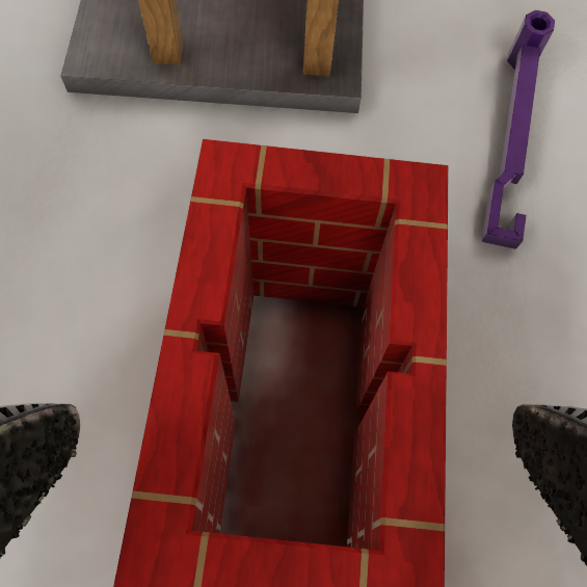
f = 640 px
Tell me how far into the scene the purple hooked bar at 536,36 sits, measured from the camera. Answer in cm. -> 28.2 centimeters
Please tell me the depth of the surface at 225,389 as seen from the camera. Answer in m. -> 0.184 meters
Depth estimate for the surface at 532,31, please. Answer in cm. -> 28.1 centimeters
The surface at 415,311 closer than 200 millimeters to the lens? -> yes
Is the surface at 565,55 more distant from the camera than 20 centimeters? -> yes
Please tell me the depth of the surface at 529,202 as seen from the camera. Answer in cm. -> 27.2 centimeters
